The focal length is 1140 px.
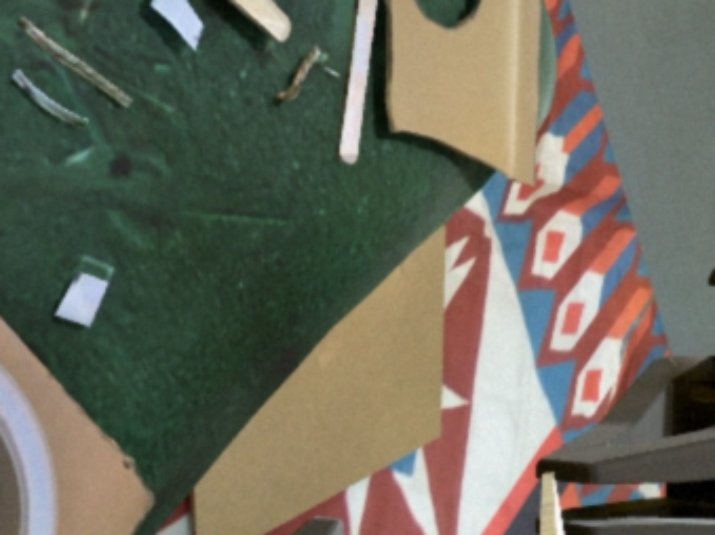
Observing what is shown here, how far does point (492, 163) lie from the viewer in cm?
48.2

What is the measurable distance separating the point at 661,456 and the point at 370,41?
260 mm

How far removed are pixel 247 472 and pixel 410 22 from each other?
1.355ft

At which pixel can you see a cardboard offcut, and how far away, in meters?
[431,76], 0.443 meters

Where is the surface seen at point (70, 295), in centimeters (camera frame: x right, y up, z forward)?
(-7.7, -0.8, 31.9)

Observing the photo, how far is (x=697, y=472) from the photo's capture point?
200mm

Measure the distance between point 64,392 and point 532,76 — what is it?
283mm

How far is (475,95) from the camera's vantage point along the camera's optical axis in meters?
0.466

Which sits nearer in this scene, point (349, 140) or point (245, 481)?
point (349, 140)

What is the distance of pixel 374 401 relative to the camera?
2.860 ft

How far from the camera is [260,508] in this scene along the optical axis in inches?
30.44

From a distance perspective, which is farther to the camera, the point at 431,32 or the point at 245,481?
the point at 245,481

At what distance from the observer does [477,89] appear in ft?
1.533

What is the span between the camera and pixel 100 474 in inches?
12.68

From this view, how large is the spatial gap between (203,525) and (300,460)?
9.7cm

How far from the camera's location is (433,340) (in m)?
0.934

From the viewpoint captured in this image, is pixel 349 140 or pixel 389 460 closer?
pixel 349 140

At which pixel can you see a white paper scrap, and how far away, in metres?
[83,295], 0.322 metres

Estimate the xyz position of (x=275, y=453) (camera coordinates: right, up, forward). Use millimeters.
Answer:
(-56, -128, 786)
